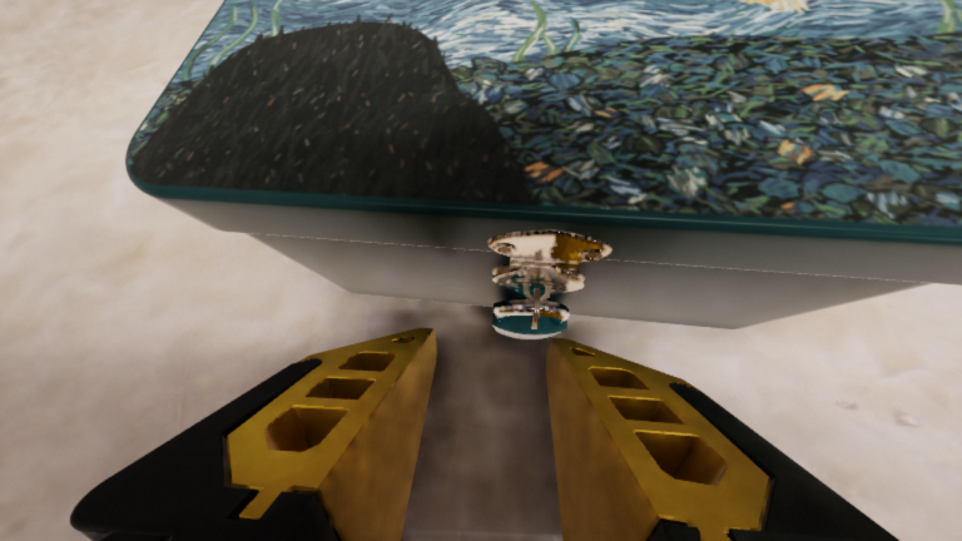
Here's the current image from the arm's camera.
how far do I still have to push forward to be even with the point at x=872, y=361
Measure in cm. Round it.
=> 1 cm
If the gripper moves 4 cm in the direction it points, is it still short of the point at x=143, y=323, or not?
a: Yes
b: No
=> b
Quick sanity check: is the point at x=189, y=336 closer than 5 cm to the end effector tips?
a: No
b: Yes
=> a
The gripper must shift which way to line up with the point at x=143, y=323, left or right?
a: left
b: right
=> a
